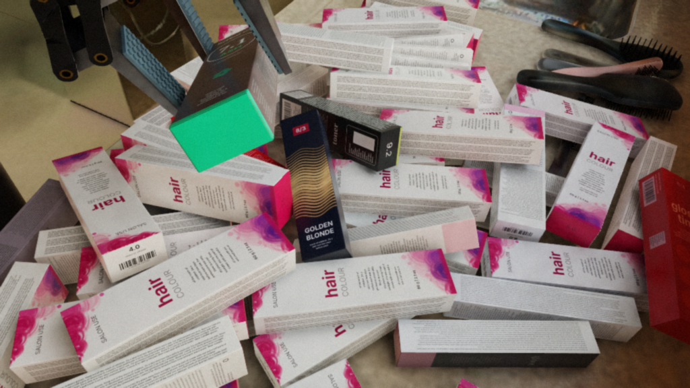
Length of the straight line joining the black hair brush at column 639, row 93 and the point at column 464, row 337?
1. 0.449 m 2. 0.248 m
1
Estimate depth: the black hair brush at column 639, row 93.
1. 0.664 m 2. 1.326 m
1
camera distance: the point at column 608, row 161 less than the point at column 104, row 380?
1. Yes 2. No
2
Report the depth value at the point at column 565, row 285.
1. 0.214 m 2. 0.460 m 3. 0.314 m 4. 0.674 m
2
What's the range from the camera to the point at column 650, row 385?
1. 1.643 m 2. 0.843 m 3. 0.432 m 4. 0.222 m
3
